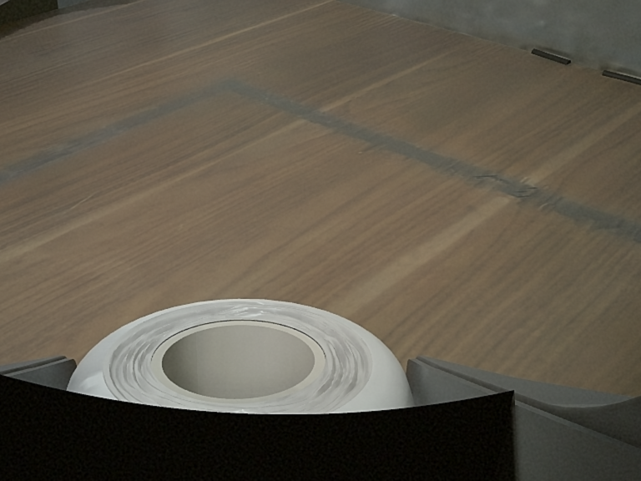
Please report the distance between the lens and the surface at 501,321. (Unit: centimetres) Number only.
45.8
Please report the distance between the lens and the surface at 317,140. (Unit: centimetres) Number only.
63.1
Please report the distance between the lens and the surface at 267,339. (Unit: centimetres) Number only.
12.9
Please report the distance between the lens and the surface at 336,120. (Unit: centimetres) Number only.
65.9
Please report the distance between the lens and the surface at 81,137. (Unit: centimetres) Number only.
63.1
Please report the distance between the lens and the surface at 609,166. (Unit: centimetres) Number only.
60.3
